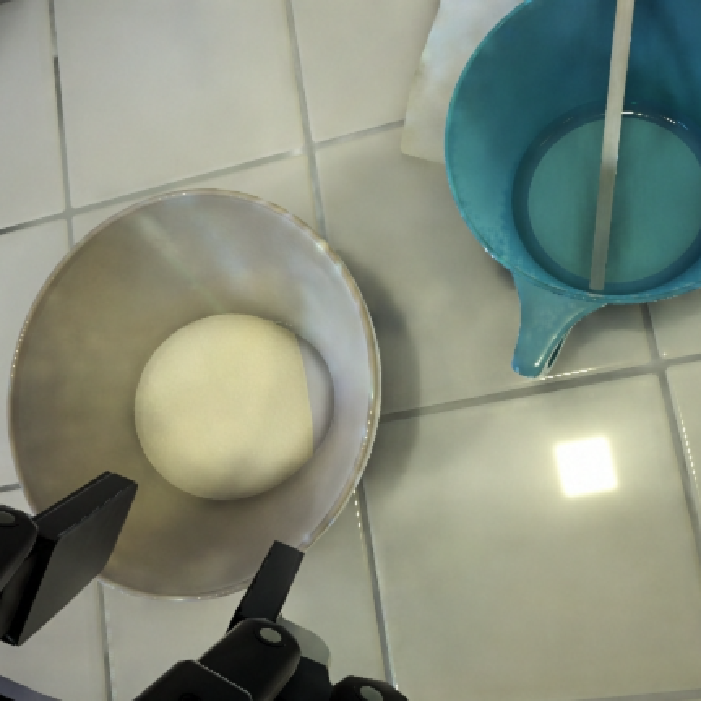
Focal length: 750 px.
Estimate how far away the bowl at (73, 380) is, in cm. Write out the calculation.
Real span ≈ 12.4 cm
Opposite edges: (64, 256), (325, 531)
Apparent span = √((325 − 64)² + (531 − 256)²) = 379 px
Distance = focal length × real span / apparent span = 750 × 12.4 / 379 = 24.5 cm
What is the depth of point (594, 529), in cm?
25.2
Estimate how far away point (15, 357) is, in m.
0.242
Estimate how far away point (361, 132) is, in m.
0.293
